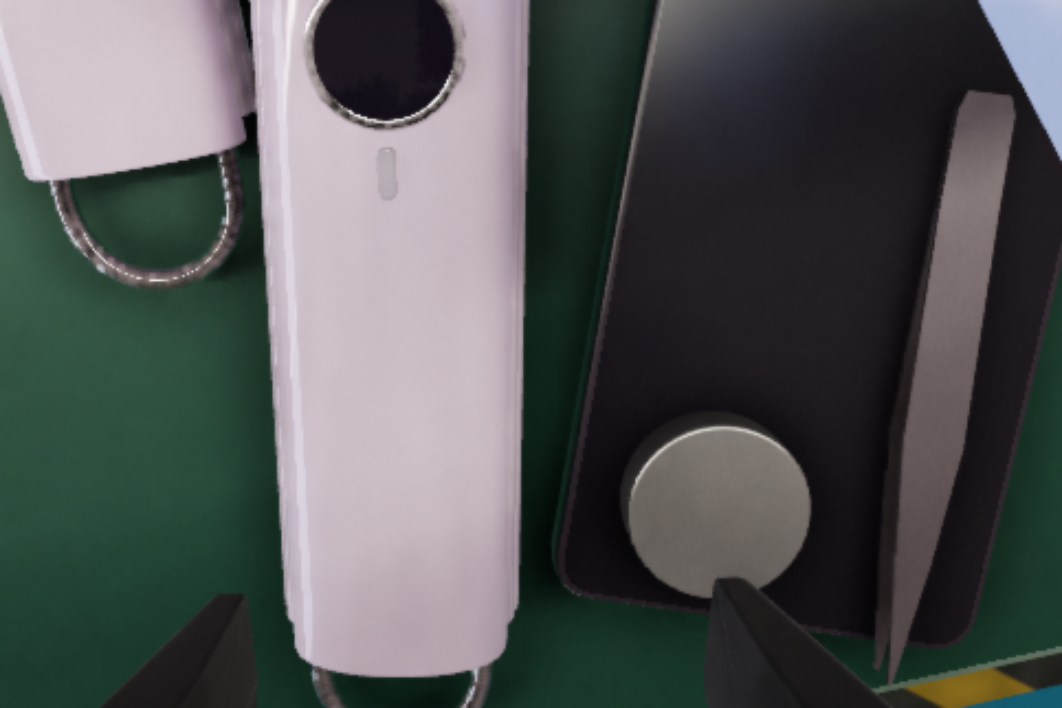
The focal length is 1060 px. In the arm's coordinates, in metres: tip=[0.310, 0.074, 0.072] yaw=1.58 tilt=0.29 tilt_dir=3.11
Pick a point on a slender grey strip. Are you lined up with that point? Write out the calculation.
Slender grey strip: pixel (957, 238)
Spot straight below the gripper: (470, 458)
Offset right in the picture ≈ 0.080 m
Offset up in the picture ≈ 0.031 m
Picture right, in the arm's axes = (cos(yaw), sin(yaw)) = (cos(1.58), sin(1.58)) = (-0.009, 1.000)
Picture up, in the arm's axes = (-sin(yaw), cos(yaw)) = (-1.000, -0.009)
Move = offset right × picture right + offset up × picture up = 0.080 × (-0.009, 1.000) + 0.031 × (-1.000, -0.009) = (-0.032, 0.080) m
New position = tip + move = (0.310, 0.074) + (-0.032, 0.080) = (0.278, 0.154) m
Length of the move = √((-0.032)² + 0.080²) = 0.086 m
Lined up (within 0.02 m)? 0.086 ≥ 0.02, so no
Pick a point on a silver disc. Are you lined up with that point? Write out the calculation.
Silver disc: pixel (700, 493)
Spot straight below the gripper: (470, 458)
Offset right in the picture ≈ 0.038 m
Offset up in the picture ≈ -0.010 m
Picture right, in the arm's axes = (cos(yaw), sin(yaw)) = (cos(1.58), sin(1.58)) = (-0.009, 1.000)
Picture up, in the arm's axes = (-sin(yaw), cos(yaw)) = (-1.000, -0.009)
Move = offset right × picture right + offset up × picture up = 0.038 × (-0.009, 1.000) + (-0.010) × (-1.000, -0.009) = (0.010, 0.038) m
New position = tip + move = (0.310, 0.074) + (0.010, 0.038) = (0.320, 0.112) m
Length of the move = √(0.010² + 0.038²) = 0.039 m
Lined up (within 0.02 m)? 0.039 ≥ 0.02, so no
